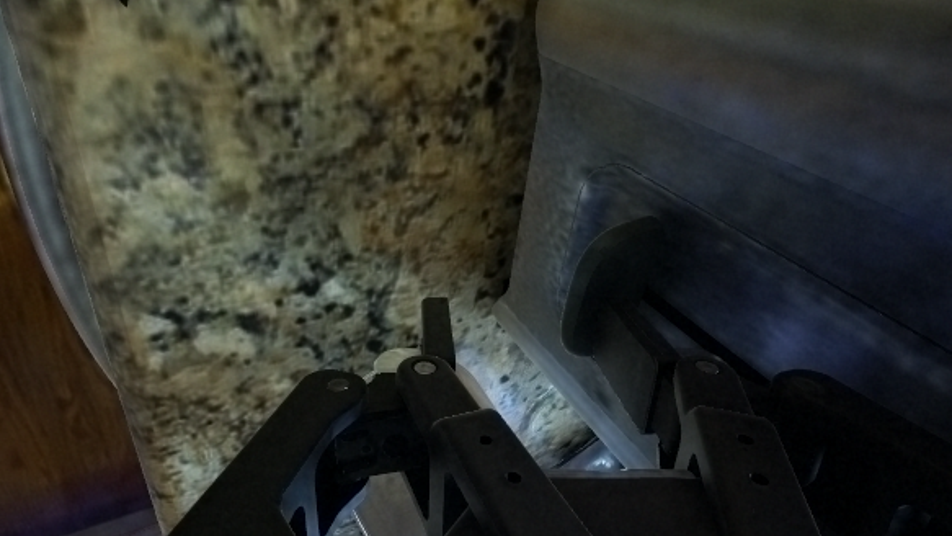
The spot at (165,347) sideways from the fingers: how far?
A. 0.13 m to the left B. 0.13 m to the right
=> A.
The spot at (371,324) sideways from the fingers: how far?
A. 0.05 m to the right B. 0.05 m to the left
=> B.
Project the fingertip-to-spot at (371,324) vector onto the approach axis: how long is it?
A. 0.04 m B. 0.07 m
=> B.
What is the depth gap between the gripper fingertips and the spot at (165,347), along the approach direction only?
A. 0.07 m B. 0.02 m C. 0.14 m D. 0.03 m
=> D.
